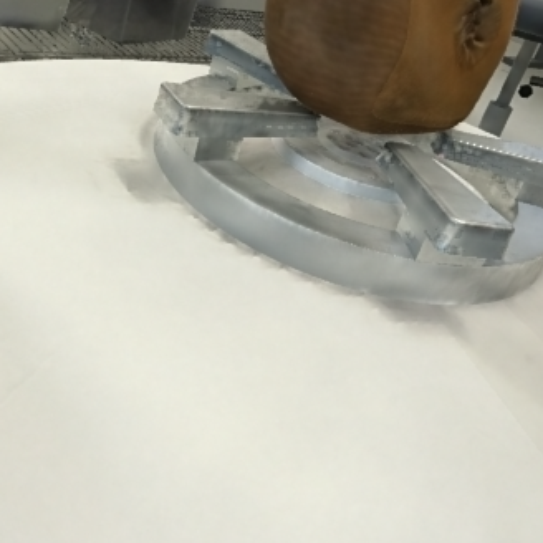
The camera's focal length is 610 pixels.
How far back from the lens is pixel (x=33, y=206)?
140 millimetres.
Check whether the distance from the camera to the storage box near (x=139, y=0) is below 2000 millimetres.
Yes.
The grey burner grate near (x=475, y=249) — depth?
137 millimetres.
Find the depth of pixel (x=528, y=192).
191 millimetres.
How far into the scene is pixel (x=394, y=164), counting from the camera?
161 millimetres.
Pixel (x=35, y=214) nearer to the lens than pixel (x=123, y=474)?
No.
